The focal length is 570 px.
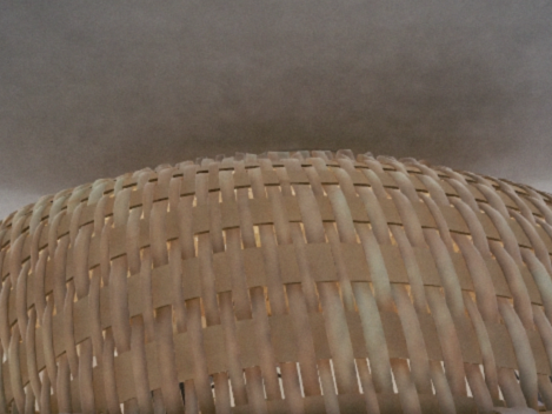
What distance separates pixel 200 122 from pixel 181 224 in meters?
0.047

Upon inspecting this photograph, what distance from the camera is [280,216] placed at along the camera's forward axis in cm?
11.7

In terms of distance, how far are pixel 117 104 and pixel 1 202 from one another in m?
0.195

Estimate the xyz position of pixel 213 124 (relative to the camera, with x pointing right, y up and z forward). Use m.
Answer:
(-0.017, 0.023, 0.158)

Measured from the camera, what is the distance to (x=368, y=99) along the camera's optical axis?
13.9 centimetres

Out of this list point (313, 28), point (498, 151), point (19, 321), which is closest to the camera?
point (313, 28)

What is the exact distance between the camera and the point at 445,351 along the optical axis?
0.333 ft

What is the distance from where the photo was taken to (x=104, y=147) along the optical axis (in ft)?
0.601

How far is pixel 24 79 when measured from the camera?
0.121 metres

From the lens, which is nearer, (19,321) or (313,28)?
(313,28)

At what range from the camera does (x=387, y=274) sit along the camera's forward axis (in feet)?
0.356

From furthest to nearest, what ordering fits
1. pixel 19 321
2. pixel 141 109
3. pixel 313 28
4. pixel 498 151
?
pixel 498 151
pixel 141 109
pixel 19 321
pixel 313 28

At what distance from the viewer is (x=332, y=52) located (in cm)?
11.0

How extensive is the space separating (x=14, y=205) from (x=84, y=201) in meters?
0.192

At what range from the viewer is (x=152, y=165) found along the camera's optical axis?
0.212 metres

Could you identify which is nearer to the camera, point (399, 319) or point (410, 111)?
point (399, 319)

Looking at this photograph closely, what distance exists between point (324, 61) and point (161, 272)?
0.054 m

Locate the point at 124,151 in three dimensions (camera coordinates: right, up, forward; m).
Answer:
(-0.051, 0.019, 0.189)

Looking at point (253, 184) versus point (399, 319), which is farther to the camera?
point (253, 184)

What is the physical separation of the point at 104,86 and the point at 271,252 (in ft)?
0.178

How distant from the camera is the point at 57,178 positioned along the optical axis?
23.4 centimetres

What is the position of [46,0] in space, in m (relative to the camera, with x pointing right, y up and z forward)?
(-0.036, 0.032, 0.088)

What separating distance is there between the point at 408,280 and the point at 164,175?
68 mm
